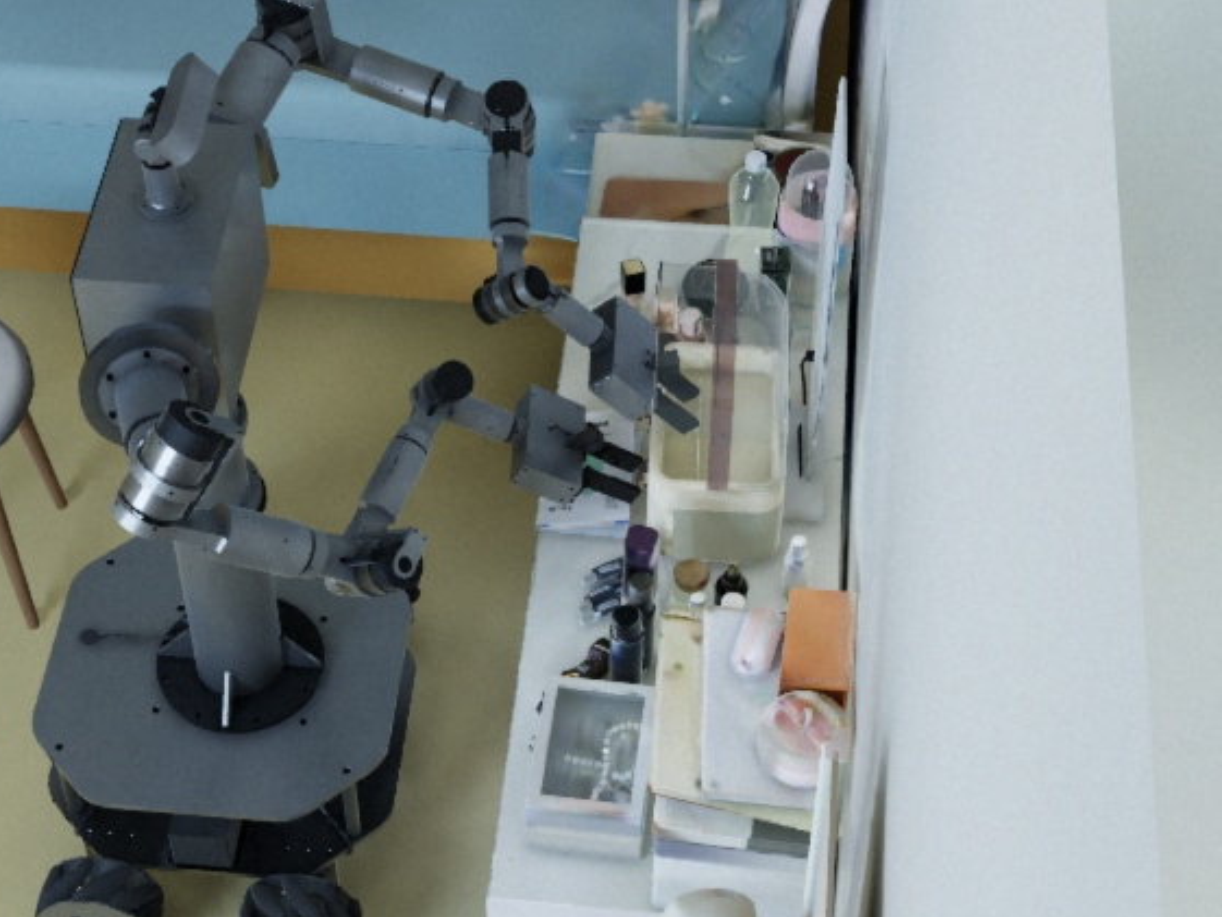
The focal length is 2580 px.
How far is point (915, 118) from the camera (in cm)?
259.8
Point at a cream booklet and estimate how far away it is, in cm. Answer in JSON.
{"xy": [669, 728], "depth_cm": 298.8}
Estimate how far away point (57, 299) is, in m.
4.813
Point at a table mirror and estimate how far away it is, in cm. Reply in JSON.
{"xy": [798, 436], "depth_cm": 353.0}
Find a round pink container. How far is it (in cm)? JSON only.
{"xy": [793, 719], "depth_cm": 291.8}
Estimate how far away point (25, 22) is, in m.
4.495
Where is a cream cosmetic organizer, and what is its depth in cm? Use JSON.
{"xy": [737, 321], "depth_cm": 327.4}
